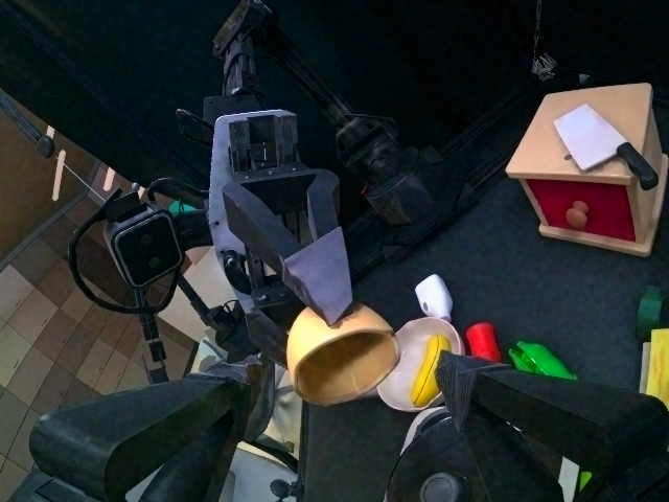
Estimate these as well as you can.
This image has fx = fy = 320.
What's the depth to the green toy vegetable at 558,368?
22.0 cm
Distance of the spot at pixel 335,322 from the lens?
10.0 cm
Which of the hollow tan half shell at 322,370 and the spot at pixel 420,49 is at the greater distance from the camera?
The spot at pixel 420,49
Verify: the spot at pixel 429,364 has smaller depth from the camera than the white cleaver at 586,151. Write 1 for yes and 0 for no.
0
